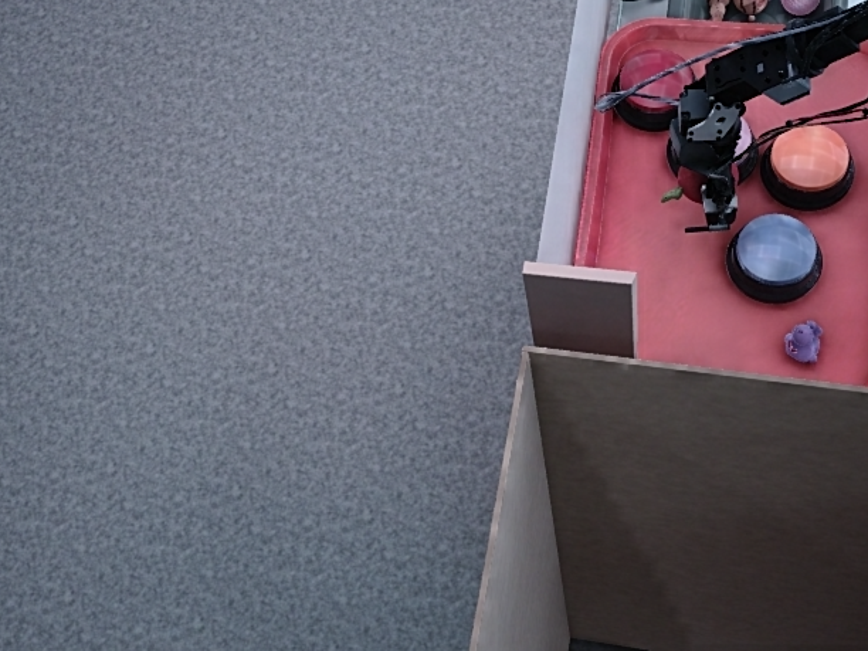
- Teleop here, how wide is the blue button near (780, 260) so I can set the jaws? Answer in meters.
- 0.09 m
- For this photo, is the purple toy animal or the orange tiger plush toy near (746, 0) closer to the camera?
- the purple toy animal
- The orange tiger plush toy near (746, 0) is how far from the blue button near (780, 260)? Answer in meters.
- 0.37 m
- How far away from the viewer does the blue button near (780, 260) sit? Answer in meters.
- 1.39 m
